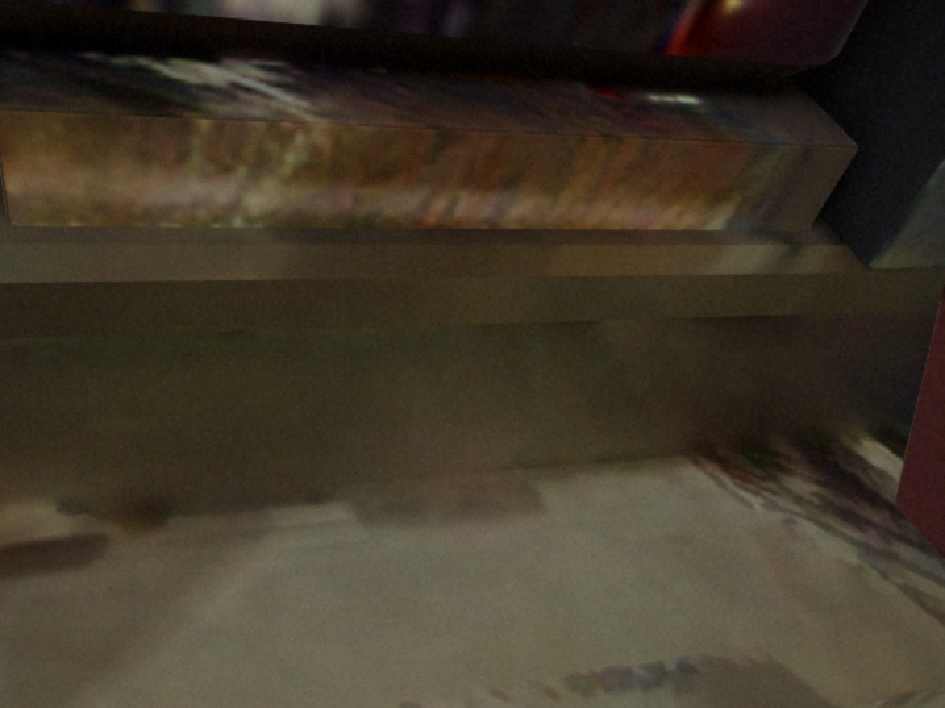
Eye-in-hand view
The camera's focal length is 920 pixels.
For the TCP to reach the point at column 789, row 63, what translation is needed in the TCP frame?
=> right 5.8 inches, up 0.1 inches, forward 12.0 inches
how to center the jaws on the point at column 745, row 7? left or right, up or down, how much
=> right 4.8 inches, up 0.9 inches
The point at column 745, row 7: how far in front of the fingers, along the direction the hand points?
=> 11.3 inches
